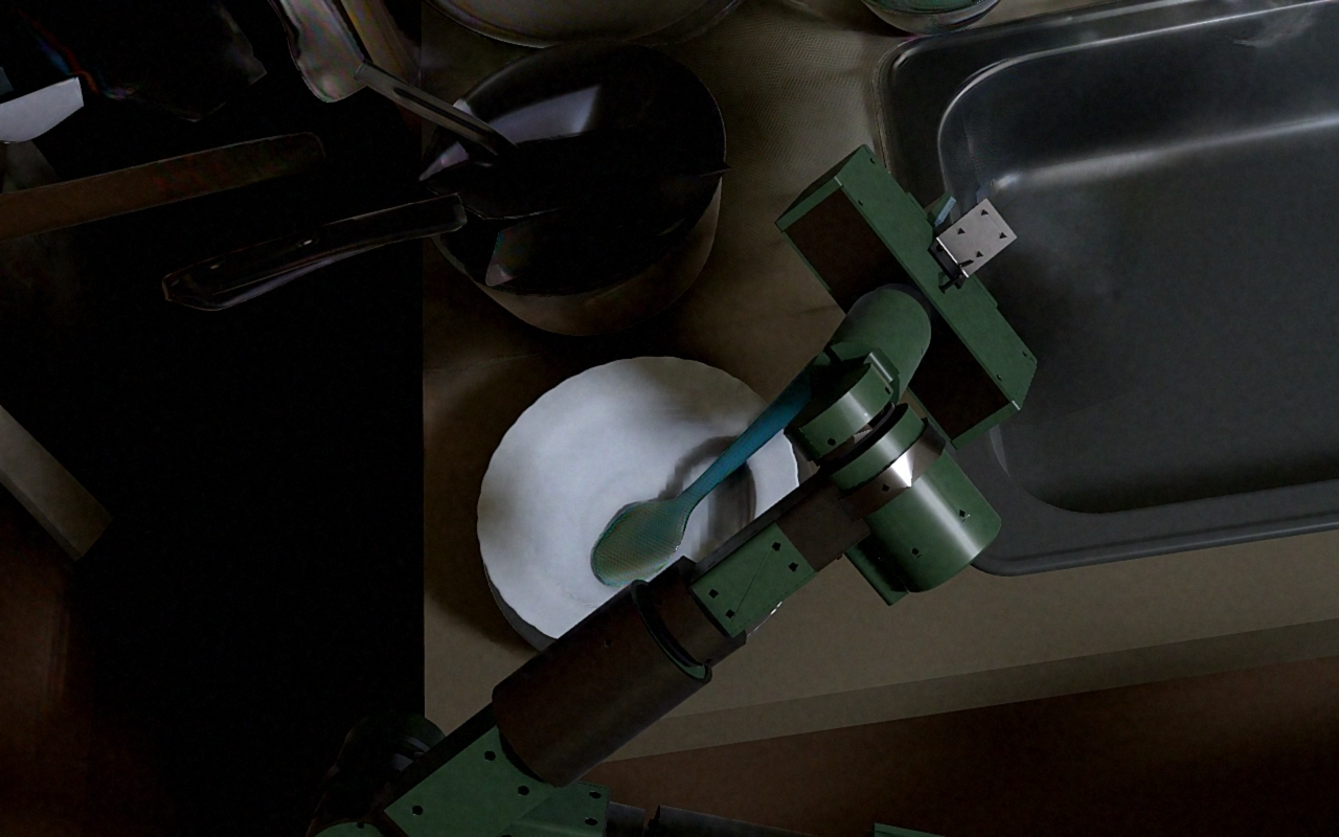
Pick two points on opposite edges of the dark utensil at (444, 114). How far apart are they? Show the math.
Real span ≈ 11.8 cm
Edges: (358, 68), (510, 150)
Span in the image = √((510 − 358)² + (150 − 68)²) = 173 px
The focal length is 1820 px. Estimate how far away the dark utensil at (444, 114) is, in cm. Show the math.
Depth = focal length × real span / span in the image = 1820 × 11.8 / 173 = 124.1 cm
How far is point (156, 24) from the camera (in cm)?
138.4
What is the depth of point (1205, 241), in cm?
135.2
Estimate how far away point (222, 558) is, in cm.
227.5
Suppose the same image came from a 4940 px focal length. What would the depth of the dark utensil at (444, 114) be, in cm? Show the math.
Depth = focal length × real span / span in the image = 4940 × 11.8 / 173 = 336.9 cm
